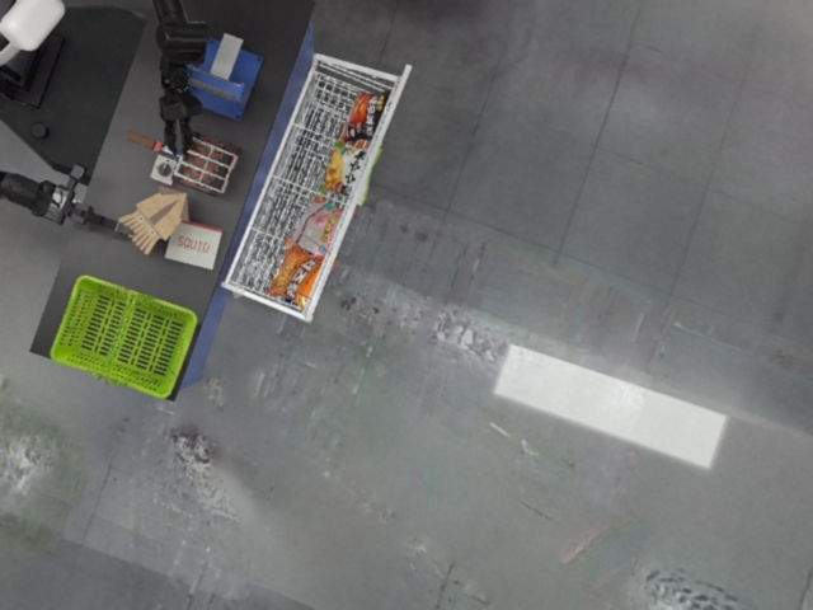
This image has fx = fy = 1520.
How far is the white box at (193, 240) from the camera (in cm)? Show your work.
Real size ≈ 11.8 cm
Edges: (188, 264), (198, 223)
Size in pixels = √((198 − 188)² + (264 − 223)²) = 42 px
Depth = focal length × real size ÷ size in pixels = 1520 × 11.8 ÷ 42 = 427.0 cm
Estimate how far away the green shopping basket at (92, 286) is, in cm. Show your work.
Real size ≈ 34.8 cm
Edges: (63, 316), (184, 360)
Size in pixels = √((184 − 63)² + (360 − 316)²) = 129 px
Depth = focal length × real size ÷ size in pixels = 1520 × 34.8 ÷ 129 = 410.0 cm
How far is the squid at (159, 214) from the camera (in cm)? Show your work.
Real size ≈ 19.4 cm
Edges: (131, 237), (186, 194)
Size in pixels = √((186 − 131)² + (237 − 194)²) = 70 px
Depth = focal length × real size ÷ size in pixels = 1520 × 19.4 ÷ 70 = 421.3 cm
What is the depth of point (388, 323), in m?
5.282
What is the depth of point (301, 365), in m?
5.267
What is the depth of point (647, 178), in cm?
532.9
